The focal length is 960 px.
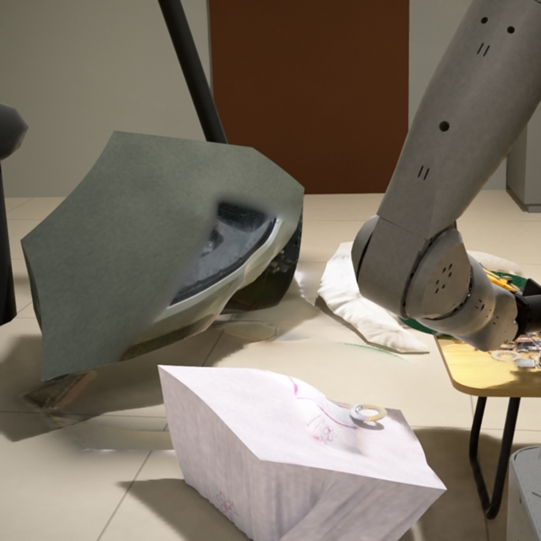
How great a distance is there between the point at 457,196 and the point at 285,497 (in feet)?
2.393

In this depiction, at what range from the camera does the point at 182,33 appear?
2606mm

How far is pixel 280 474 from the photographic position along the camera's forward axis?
1.524 m

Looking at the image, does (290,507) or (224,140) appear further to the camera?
(224,140)

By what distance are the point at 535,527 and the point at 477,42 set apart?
0.590 metres

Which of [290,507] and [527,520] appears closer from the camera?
[527,520]

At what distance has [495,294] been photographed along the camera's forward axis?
1276 millimetres

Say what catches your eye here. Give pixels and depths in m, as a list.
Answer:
- white cloth-covered block (286, 449): 1.556 m

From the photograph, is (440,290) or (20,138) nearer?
(440,290)

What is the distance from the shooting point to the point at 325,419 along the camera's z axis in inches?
65.05

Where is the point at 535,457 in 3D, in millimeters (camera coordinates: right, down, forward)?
(373, 263, 1345)

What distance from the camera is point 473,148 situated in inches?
37.99

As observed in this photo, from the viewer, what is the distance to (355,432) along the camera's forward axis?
1.676 m

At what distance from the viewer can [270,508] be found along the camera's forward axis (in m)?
1.549

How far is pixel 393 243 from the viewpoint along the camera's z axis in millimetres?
1003

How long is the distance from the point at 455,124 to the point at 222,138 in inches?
73.78

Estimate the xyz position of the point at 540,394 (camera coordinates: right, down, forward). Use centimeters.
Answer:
(42.0, 19.3, 148.7)

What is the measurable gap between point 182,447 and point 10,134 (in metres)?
0.785
